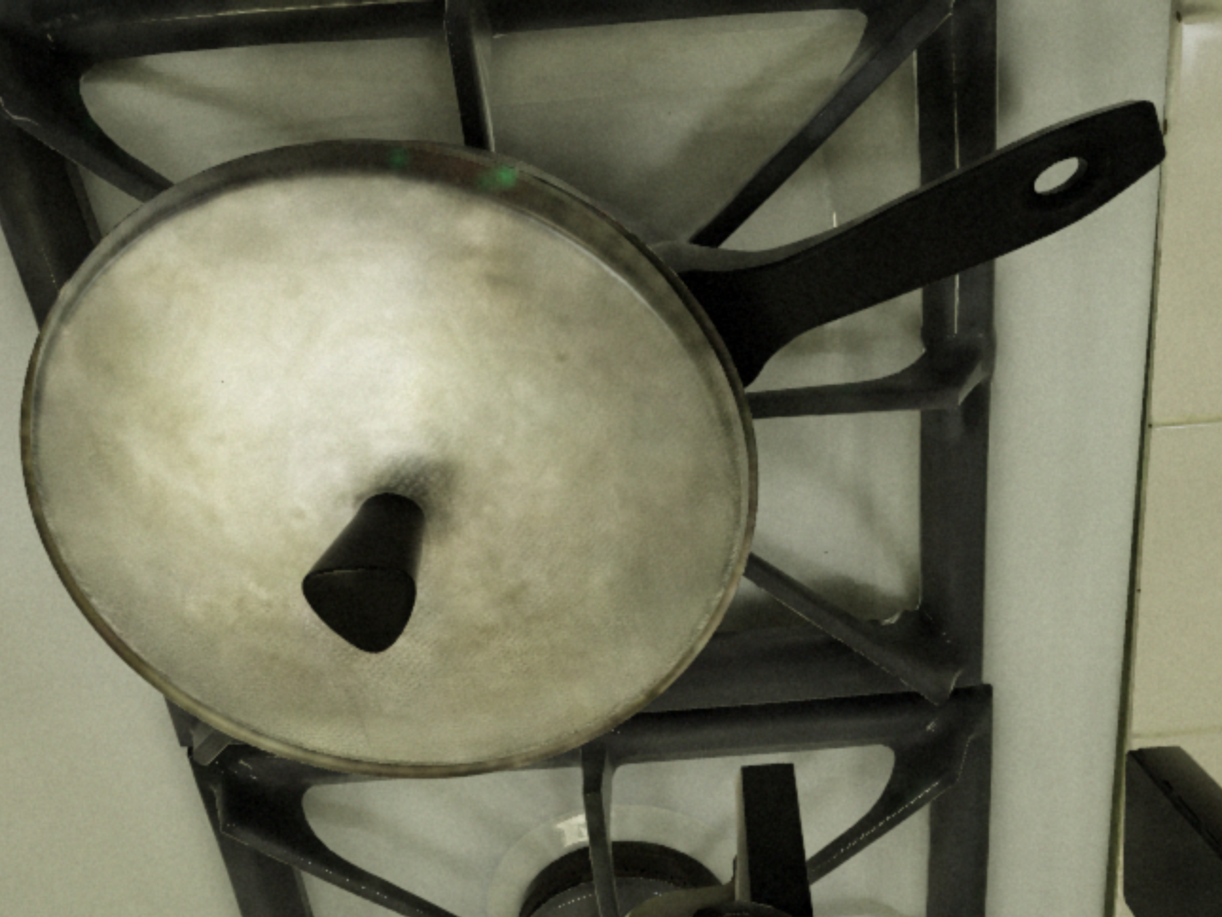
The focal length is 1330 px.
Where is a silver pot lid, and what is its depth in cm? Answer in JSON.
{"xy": [324, 457], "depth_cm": 28.0}
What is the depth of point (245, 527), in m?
0.289
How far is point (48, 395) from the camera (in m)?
0.274
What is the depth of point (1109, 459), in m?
0.400
